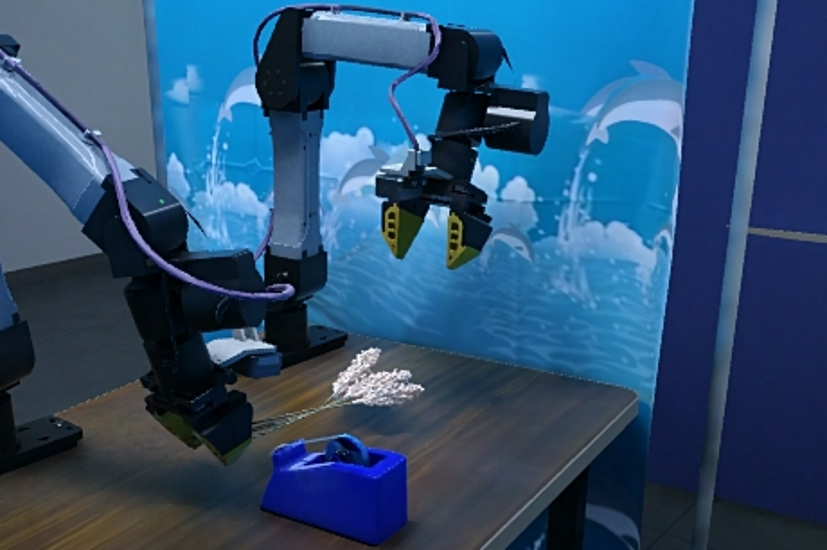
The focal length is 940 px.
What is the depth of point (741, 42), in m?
2.15
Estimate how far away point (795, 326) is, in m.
2.26
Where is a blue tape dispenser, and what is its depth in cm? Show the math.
Pixel: (304, 498)
Edge pixels: (273, 466), (408, 507)
Size in the image = sqrt((408 - 273)**2 + (507 - 466)**2) = 141 px
Actual size ~ 13.7 cm
Distance = focal length * actual size / size in the image = 940 * 13.7 / 141 = 91.3 cm
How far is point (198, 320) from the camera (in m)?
0.86
